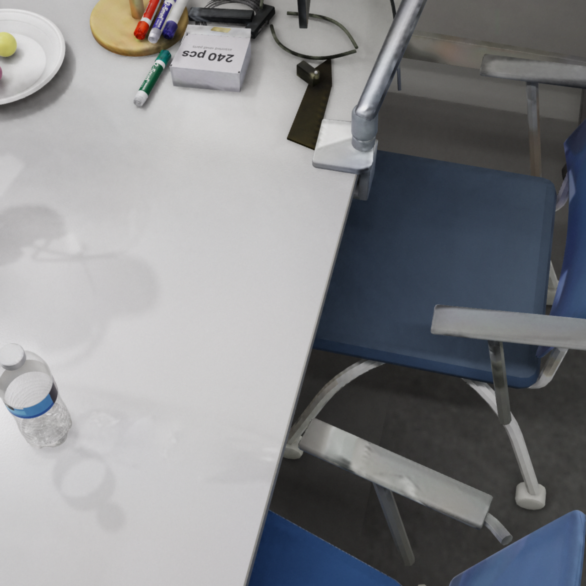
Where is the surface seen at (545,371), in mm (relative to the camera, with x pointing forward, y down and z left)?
(1612, 133, -426)

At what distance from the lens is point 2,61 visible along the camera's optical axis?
1.594 meters

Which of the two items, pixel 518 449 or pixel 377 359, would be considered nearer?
pixel 377 359

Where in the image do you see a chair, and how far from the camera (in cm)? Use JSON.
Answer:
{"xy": [371, 458], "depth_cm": 127.7}

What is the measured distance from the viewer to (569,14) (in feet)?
7.548

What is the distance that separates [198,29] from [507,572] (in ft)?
3.236

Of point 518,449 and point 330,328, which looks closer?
point 330,328

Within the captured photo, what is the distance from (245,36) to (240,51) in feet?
0.116

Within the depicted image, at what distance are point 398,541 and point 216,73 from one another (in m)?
0.785

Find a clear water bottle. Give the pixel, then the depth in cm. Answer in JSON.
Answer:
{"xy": [43, 409], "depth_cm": 113.0}

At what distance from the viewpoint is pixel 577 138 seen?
5.725 ft

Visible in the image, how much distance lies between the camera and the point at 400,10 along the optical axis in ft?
4.566

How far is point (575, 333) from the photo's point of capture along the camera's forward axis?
1.392 m

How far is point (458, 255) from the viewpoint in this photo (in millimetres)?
1747

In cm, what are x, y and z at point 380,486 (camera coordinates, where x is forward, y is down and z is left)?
(131.0, 26.5, -12.0)

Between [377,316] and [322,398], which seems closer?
[377,316]

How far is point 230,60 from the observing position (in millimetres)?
1543

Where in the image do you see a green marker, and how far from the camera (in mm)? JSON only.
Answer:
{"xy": [143, 89], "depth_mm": 1541}

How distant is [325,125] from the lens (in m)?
1.505

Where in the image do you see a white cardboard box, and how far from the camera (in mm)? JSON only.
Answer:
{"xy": [227, 47], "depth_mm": 1560}

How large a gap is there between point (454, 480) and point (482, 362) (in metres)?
0.404
